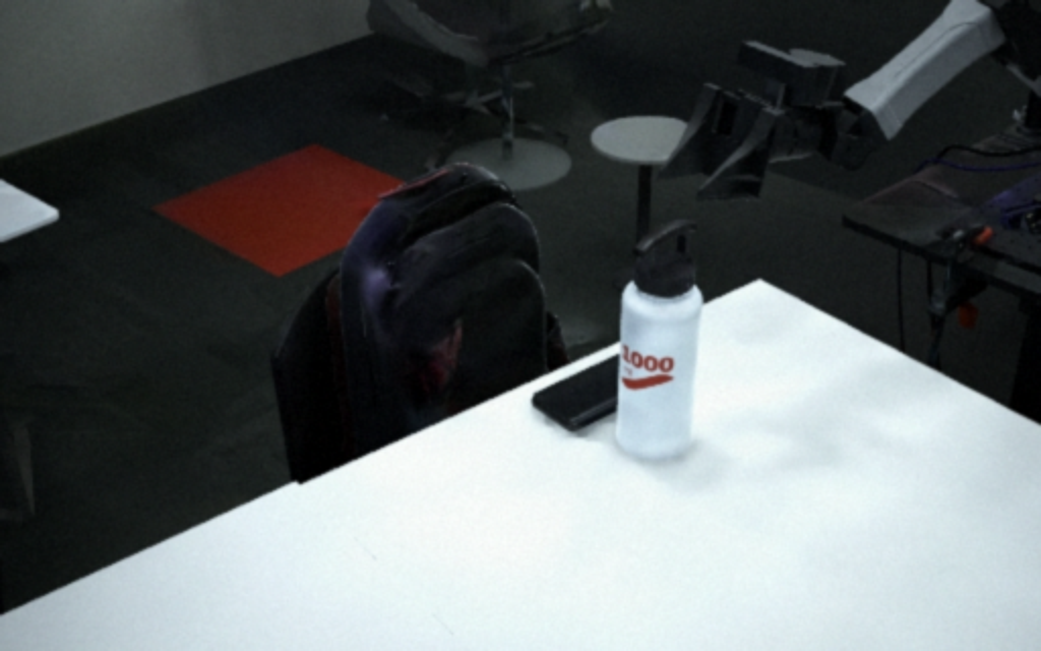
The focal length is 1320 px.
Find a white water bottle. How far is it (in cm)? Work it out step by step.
Location: (671, 342)
Edge pixels: (620, 368), (697, 374)
Apparent size = √((697 − 620)² + (374 − 368)²) = 77 px
Real size ≈ 8.7 cm
Distance = focal length × real size / apparent size = 1320 × 8.7 / 77 = 149.1 cm
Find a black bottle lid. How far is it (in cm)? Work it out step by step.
Location: (659, 279)
Edge pixels: (665, 223), (665, 296)
Apparent size = 296 − 223 = 73 px
Real size ≈ 7.9 cm
Distance = focal length × real size / apparent size = 1320 × 7.9 / 73 = 142.8 cm
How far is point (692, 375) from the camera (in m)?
1.499
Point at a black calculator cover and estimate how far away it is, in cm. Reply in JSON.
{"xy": [576, 399], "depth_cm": 161.5}
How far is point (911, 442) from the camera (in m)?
1.568
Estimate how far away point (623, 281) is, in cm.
335.6
